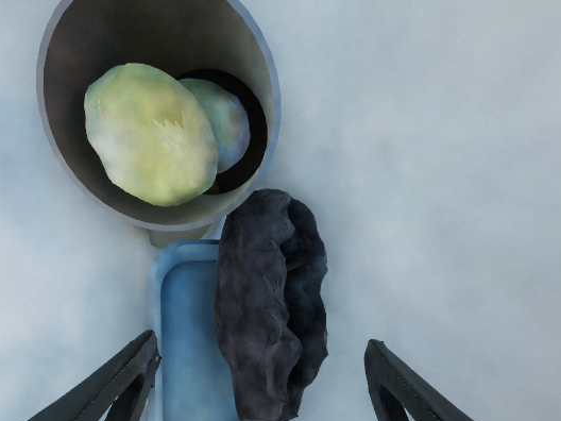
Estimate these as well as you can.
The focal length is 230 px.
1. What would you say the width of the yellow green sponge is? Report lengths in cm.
4.6 cm
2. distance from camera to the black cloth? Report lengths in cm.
10.0 cm
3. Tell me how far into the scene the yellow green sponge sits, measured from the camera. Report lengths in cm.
8.1 cm
